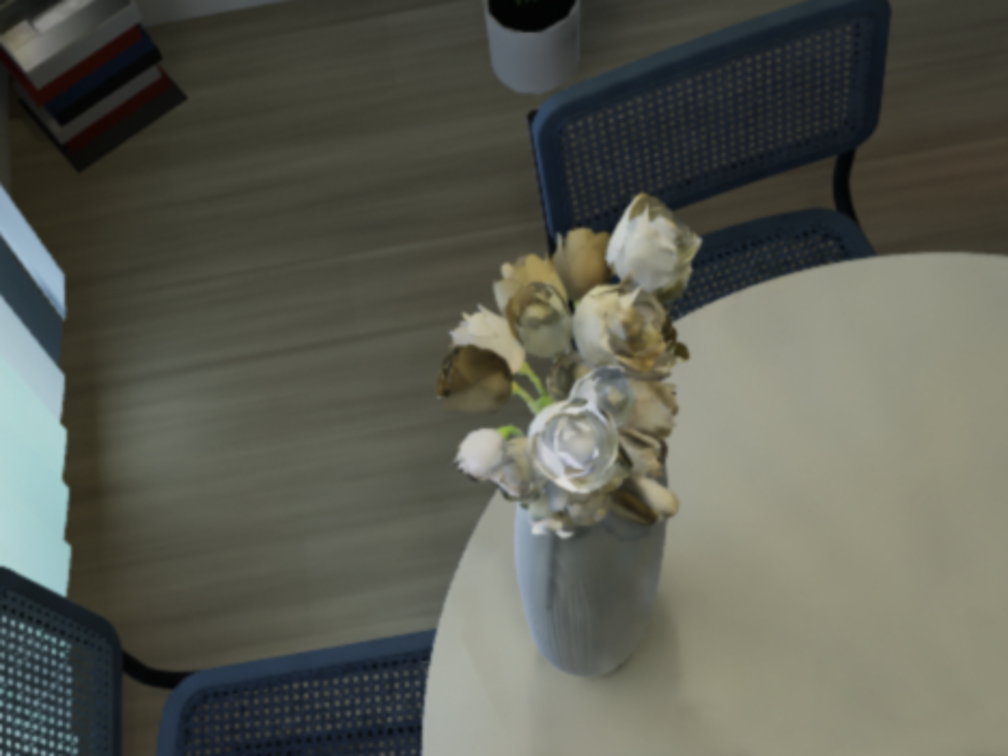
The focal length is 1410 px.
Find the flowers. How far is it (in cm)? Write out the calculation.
Location: (610, 397)
Edge pixels: (549, 533), (576, 228)
Size in the image = √((576 - 549)² + (533 - 228)²) = 306 px
Actual size ≈ 21.4 cm
Distance from the camera = focal length · actual size / size in the image = 1410 · 21.4 / 306 = 98.6 cm
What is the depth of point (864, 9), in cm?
167.7
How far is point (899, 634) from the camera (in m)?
1.468
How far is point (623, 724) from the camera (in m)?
1.458
